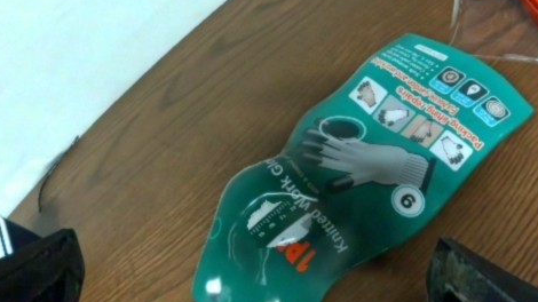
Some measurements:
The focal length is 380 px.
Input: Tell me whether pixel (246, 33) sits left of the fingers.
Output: yes
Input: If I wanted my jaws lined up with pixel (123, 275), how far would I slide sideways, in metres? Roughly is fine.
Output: left 0.13 m
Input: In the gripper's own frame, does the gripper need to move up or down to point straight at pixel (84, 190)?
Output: down
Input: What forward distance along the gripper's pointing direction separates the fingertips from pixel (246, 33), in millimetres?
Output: around 382 mm
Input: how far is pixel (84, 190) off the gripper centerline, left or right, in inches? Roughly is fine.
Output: left 9 in
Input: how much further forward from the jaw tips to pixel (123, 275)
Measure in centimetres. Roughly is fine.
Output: around 17 cm
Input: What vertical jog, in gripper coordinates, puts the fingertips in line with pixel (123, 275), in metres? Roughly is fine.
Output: down 0.21 m
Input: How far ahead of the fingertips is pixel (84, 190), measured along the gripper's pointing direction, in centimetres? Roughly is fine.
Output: around 29 cm
